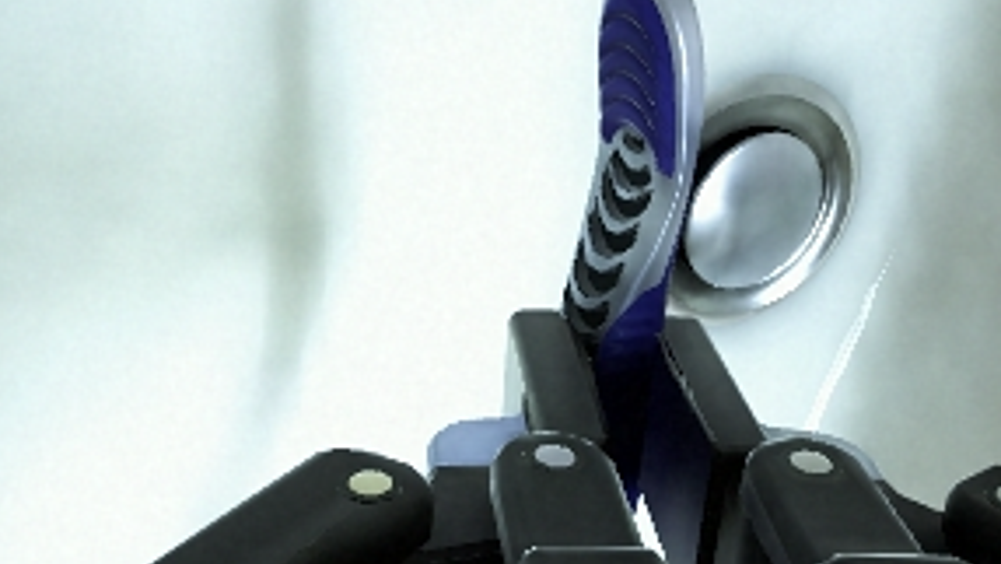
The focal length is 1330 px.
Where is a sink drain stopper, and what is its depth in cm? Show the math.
Location: (729, 208)
Opposite edges: (703, 277), (797, 137)
Apparent size = √((797 − 703)² + (277 − 137)²) = 169 px
Real size ≈ 3.6 cm
Depth = focal length × real size ÷ apparent size = 1330 × 3.6 ÷ 169 = 28.3 cm
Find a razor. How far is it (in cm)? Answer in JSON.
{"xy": [645, 1], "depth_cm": 14.3}
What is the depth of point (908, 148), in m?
0.30
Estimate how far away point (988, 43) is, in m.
0.29
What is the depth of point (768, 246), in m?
0.30
